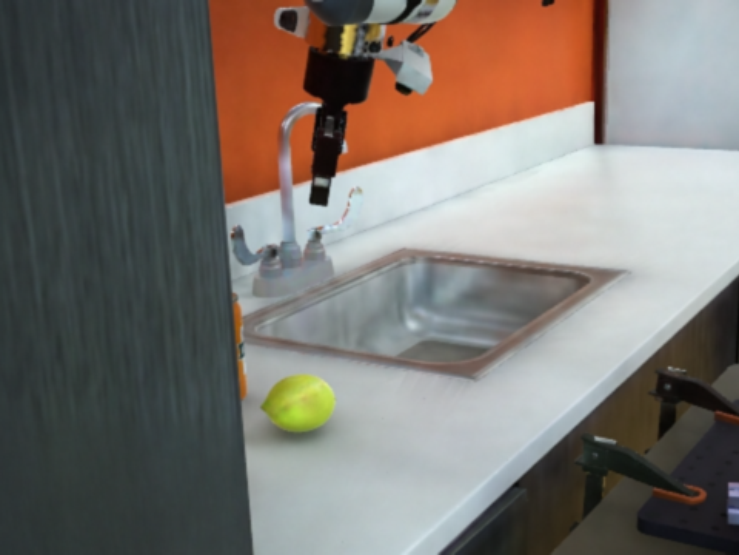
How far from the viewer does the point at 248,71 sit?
1.570 meters

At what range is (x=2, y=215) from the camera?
1.466 feet

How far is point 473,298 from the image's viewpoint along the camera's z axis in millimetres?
1622

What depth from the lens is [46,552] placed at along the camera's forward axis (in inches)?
19.11

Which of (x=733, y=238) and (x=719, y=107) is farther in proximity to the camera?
(x=719, y=107)

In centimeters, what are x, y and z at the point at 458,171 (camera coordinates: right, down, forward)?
(16.8, -20.1, 210.7)

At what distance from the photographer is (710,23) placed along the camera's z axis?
2516 millimetres

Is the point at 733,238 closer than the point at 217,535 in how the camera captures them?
No

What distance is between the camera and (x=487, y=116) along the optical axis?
2.225 metres

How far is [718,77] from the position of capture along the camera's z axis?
8.316 feet

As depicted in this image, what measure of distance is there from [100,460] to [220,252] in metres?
0.120

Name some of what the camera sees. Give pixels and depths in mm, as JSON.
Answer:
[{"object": "yellow green lime", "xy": [290, 412], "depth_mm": 991}, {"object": "faucet spout", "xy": [284, 195], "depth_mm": 1494}, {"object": "faucet handle", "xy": [237, 242], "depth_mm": 1381}]

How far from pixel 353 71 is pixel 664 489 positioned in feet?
1.848

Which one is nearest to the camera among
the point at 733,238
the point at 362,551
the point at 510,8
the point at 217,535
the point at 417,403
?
the point at 217,535

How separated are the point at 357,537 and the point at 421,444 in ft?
0.569

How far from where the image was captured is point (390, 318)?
1.624 metres

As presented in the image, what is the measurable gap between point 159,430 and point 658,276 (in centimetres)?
107.4

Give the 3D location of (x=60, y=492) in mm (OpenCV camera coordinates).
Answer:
(-134, 94, 489)
